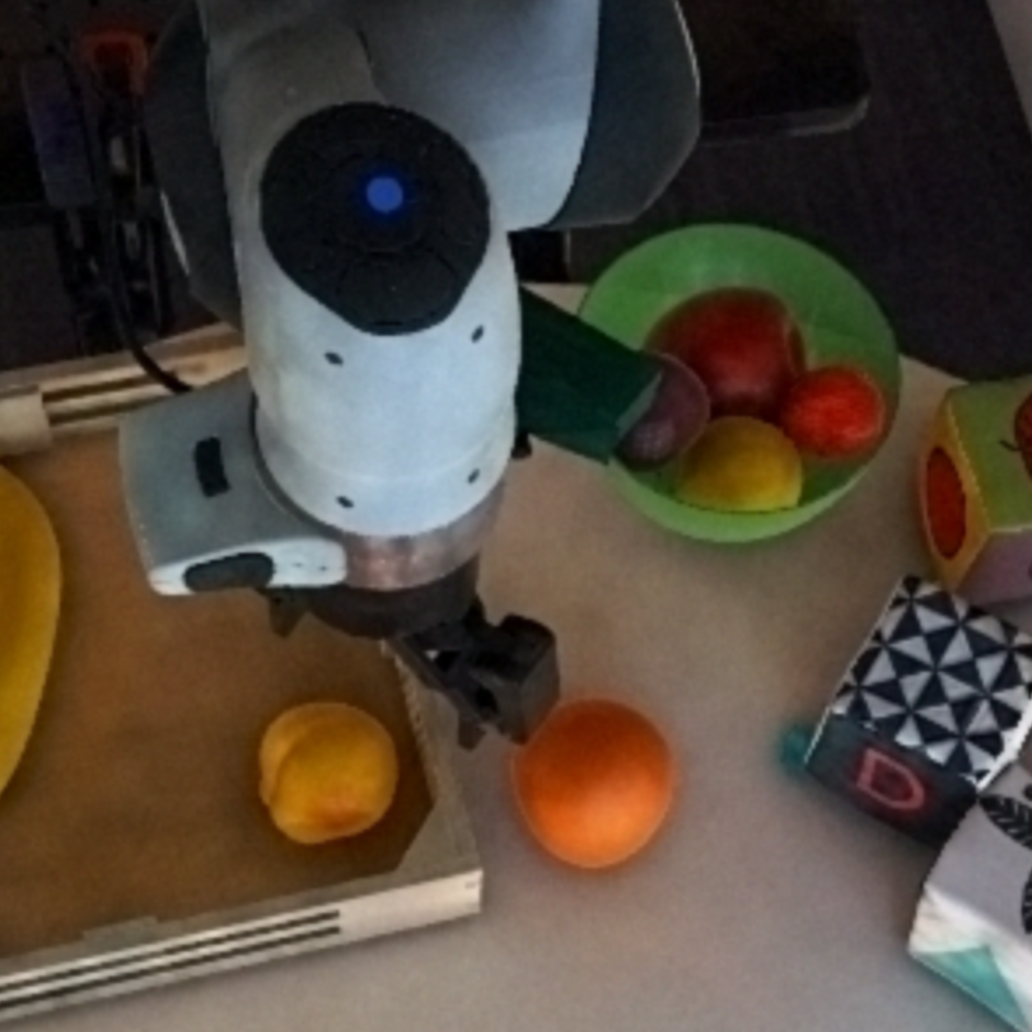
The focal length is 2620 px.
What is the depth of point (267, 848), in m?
1.166
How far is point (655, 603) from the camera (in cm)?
124.4
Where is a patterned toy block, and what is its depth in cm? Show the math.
Position in the image: (953, 732)
Opposite edges: (862, 810), (991, 612)
Size in pixels = sqrt((991 - 862)^2 + (810 - 612)^2) = 236 px
True size: about 11.1 cm
Depth = focal length * true size / size in pixels = 2620 * 11.1 / 236 = 123.2 cm
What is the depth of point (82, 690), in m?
1.180
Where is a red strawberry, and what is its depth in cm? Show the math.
Position in the image: (823, 425)
Opposite edges: (784, 424), (881, 400)
Size in pixels = sqrt((881 - 784)^2 + (424 - 400)^2) = 100 px
True size: about 4.6 cm
Depth = focal length * true size / size in pixels = 2620 * 4.6 / 100 = 120.5 cm
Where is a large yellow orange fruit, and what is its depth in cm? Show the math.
Position in the image: (323, 781)
Opposite edges: (263, 773), (397, 773)
Size in pixels = 397 - 263 = 134 px
True size: about 5.8 cm
Depth = focal length * true size / size in pixels = 2620 * 5.8 / 134 = 113.4 cm
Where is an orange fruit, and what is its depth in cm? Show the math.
Position in the image: (606, 788)
Opposite edges: (538, 835), (653, 720)
Size in pixels = sqrt((653 - 538)^2 + (835 - 720)^2) = 163 px
True size: about 7.2 cm
Depth = focal length * true size / size in pixels = 2620 * 7.2 / 163 = 115.7 cm
